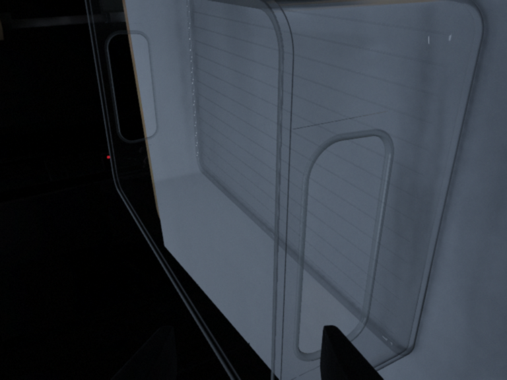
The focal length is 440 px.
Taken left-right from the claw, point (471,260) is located 8.0 centimeters right.
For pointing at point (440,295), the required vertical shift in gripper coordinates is down.
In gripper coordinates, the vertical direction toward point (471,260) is down.
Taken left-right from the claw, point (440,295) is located 7.6 centimeters right.
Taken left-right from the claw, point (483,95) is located 7.5 centimeters right.
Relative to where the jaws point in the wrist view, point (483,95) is 4.8 centimeters up.
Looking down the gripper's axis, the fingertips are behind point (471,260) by 5.1 centimeters.
